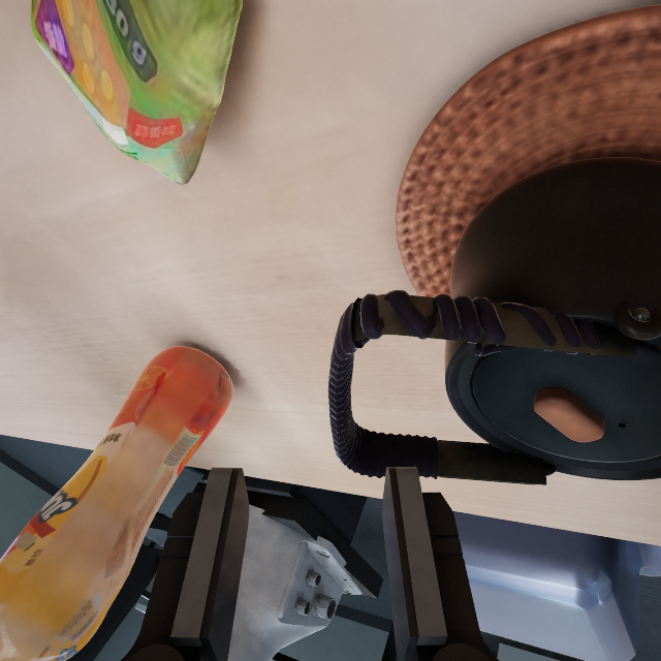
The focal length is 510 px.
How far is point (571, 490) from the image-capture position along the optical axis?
32.3cm

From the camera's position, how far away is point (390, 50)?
167mm

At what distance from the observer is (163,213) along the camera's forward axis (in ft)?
0.89

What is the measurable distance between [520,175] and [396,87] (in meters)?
0.05

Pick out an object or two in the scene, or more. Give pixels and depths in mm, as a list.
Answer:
- black kettle (575, 295): 125 mm
- drink bottle (191, 387): 341 mm

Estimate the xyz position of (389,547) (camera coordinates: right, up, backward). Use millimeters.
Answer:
(13, -49, -115)

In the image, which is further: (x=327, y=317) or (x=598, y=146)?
(x=327, y=317)

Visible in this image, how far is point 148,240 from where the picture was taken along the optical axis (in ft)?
0.96

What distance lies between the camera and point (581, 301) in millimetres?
124

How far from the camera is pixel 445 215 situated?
198mm

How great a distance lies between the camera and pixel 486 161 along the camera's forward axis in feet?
0.57

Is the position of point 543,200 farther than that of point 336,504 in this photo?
No

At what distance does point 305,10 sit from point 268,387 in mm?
256

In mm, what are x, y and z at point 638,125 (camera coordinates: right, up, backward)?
(91, 60, -150)

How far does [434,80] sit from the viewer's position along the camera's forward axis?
0.554 feet

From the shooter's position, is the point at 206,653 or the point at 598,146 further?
the point at 598,146

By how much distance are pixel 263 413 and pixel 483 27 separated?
31.8 cm

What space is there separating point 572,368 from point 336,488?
0.36 meters
